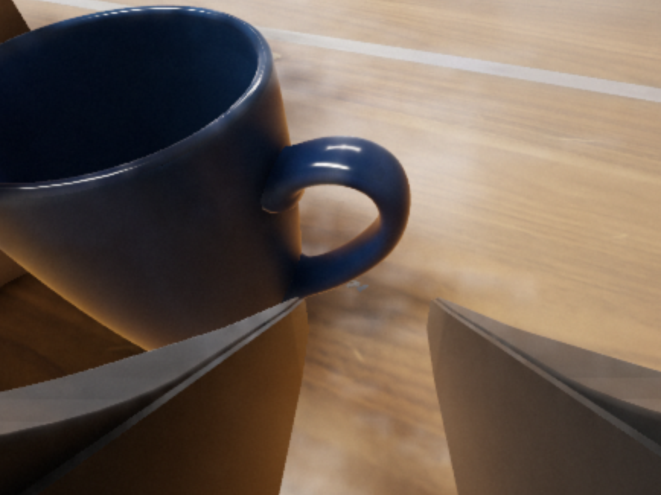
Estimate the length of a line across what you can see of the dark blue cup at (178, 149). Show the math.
Physical size ≈ 7.9 cm
Endpoints: (51, 289), (270, 50)
Size in pixels = √((270 − 51)² + (289 − 50)²) = 324 px
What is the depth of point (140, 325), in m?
0.12
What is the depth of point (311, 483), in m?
0.13
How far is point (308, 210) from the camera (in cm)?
21.0
